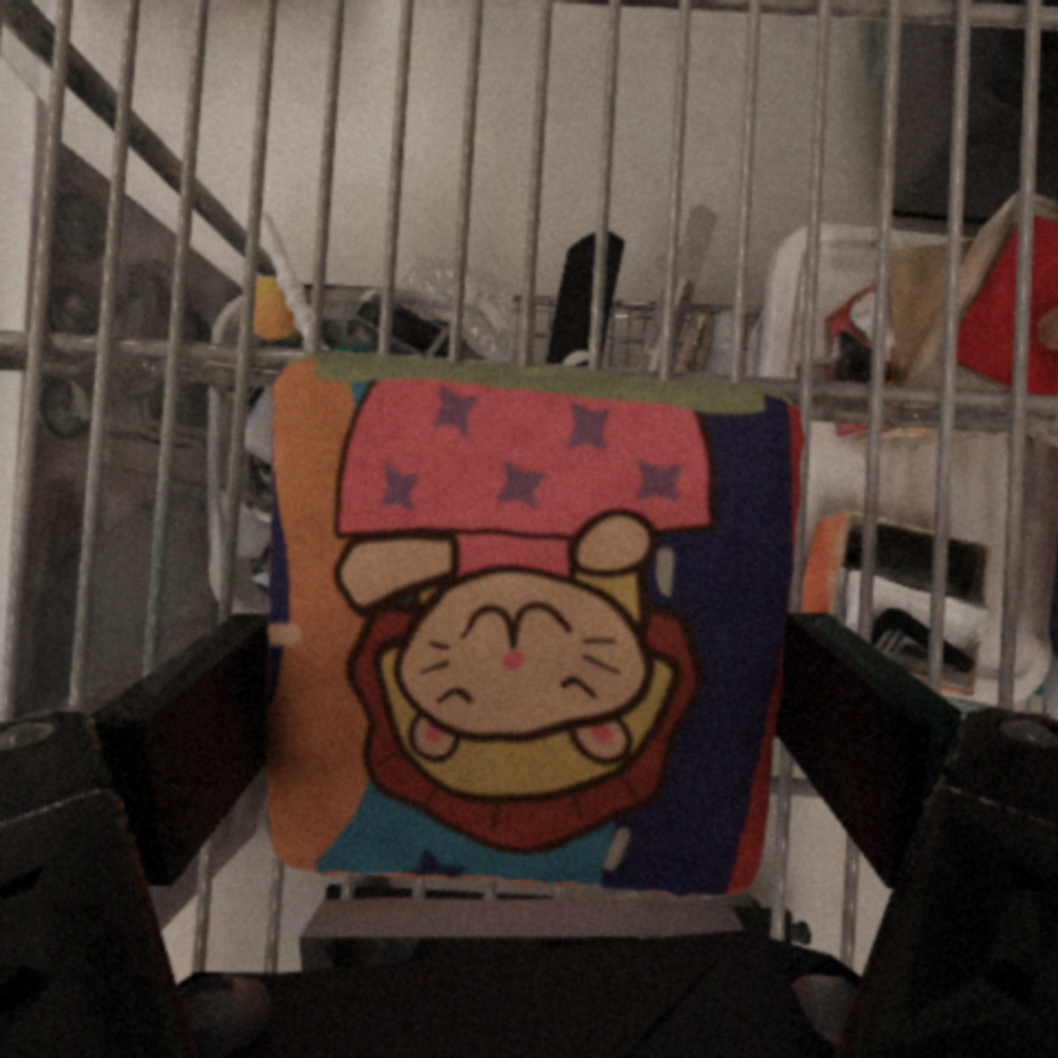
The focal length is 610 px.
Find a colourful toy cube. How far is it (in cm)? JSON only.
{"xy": [486, 627], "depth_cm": 9.0}
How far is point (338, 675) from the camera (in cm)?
9.0
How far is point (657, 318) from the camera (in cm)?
71.3
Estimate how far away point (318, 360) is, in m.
0.093
